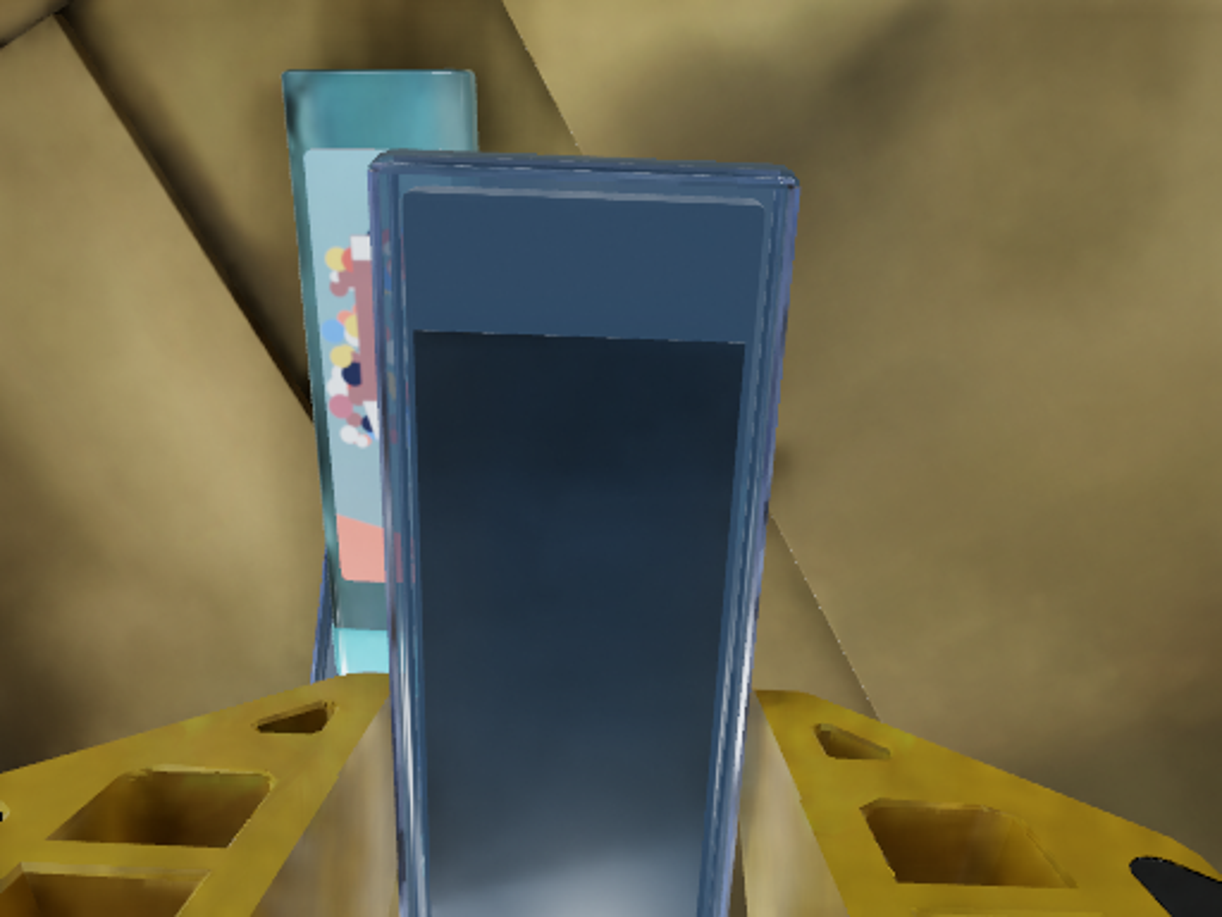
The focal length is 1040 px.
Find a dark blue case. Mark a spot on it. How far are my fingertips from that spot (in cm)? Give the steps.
Where the fingertips would meet: pixel (572, 721), depth ≈ 9.8 cm
Dark blue case: pixel (619, 550), depth ≈ 8.2 cm
Ahead = object depth - fingertip depth = 8.2 - 9.8 = -1.6 cm
Right of the fingertips ≈ 0.4 cm
Down from the fingertips ≈ -1.8 cm
Distance = √(ahead² + right² + down²) = √((-1.6)² + 0.4² + (-1.8)²) = 2.4 cm
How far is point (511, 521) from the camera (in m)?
0.081
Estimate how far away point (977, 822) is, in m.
0.075
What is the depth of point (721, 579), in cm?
8.3
